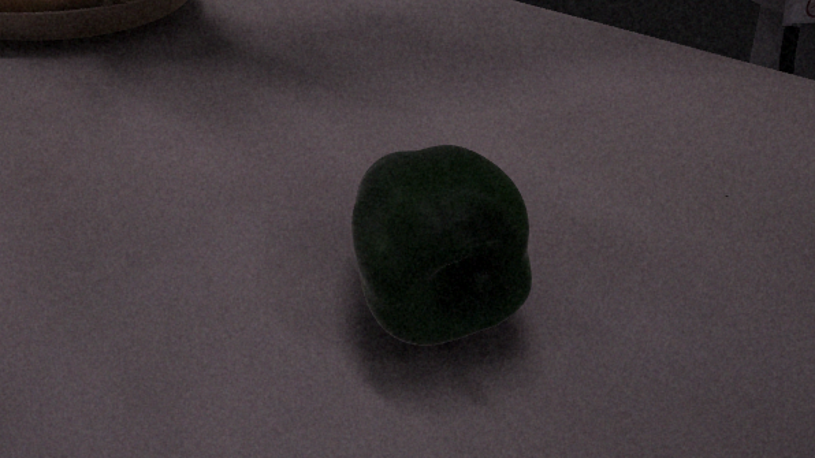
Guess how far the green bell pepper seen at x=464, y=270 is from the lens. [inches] 12.4 inches.
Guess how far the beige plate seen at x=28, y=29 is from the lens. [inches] 24.5 inches.
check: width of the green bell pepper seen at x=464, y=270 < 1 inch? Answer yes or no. No.
